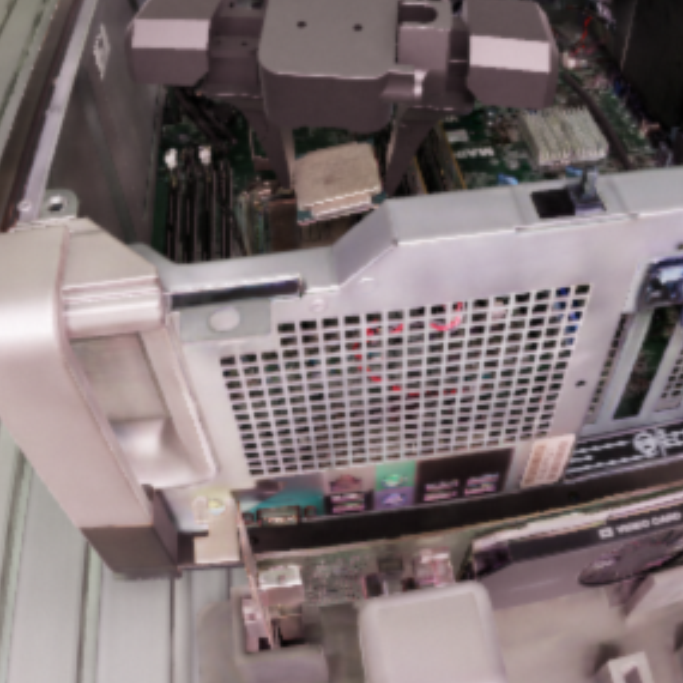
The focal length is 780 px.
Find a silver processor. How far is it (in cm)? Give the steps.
Pixel: (331, 192)
Endpoints: (294, 190), (380, 171)
Size in pixels = sqrt((380 - 294)^2 + (190 - 171)^2) = 88 px
Physical size ≈ 4.4 cm
Depth = focal length * physical size / size in pixels = 780 * 4.4 / 88 = 39.0 cm
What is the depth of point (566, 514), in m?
0.224
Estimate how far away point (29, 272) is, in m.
0.205
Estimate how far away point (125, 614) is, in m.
0.299
